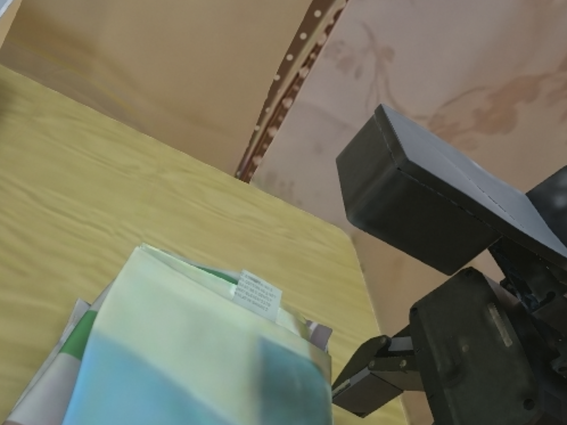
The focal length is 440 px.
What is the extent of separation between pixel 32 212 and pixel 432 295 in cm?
26.4

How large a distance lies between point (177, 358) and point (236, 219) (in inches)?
10.26

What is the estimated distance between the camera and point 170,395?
171 mm

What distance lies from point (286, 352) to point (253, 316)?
0.025m

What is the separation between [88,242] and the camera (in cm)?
31.1

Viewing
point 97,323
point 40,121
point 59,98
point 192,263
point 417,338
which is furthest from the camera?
point 59,98

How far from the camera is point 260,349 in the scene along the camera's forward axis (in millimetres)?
220

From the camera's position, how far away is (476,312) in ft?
0.689

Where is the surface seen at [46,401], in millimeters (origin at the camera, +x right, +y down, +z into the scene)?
(-95, 76, 174)

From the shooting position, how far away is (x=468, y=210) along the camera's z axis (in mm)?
137

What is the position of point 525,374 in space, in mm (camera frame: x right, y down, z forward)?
(91, 61, 176)

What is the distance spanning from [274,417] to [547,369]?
111mm

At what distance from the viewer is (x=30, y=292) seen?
0.258 meters

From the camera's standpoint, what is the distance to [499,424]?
6.86 inches

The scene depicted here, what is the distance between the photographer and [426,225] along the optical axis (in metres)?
0.141

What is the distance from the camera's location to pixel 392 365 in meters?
0.255

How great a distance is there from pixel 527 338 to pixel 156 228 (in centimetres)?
27.0

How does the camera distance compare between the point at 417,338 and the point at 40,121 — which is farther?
the point at 40,121

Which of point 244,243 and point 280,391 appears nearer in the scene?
point 280,391

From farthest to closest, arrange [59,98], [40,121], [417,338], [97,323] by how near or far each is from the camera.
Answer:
1. [59,98]
2. [40,121]
3. [417,338]
4. [97,323]

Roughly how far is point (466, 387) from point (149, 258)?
0.152 m

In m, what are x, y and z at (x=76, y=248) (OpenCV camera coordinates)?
(-0.144, 0.025, 0.301)

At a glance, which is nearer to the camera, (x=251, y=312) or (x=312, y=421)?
(x=312, y=421)
